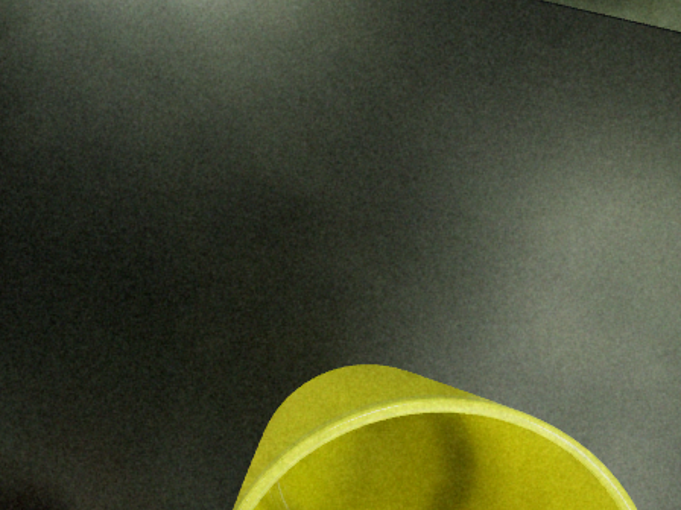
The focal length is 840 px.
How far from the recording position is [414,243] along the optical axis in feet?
0.919

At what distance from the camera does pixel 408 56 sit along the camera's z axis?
0.275 meters

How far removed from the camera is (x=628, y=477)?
29.4 cm

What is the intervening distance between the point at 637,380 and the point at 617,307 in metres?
0.026

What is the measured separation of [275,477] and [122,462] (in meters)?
0.157

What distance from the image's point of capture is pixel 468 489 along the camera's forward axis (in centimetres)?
22.2

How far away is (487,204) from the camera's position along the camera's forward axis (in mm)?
282

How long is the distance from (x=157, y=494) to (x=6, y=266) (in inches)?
3.64

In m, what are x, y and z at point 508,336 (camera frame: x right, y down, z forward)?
(0.055, 0.028, 0.286)

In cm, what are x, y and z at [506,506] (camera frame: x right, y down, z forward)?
(3.9, 6.1, 20.2)

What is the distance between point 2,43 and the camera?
0.855 feet

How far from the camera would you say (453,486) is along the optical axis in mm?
225

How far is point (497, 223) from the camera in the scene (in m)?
0.283

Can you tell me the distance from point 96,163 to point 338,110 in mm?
80

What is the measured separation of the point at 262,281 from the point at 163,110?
6.4cm

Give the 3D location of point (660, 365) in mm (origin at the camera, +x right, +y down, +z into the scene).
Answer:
(106, 38, 292)

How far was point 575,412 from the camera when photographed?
290 millimetres
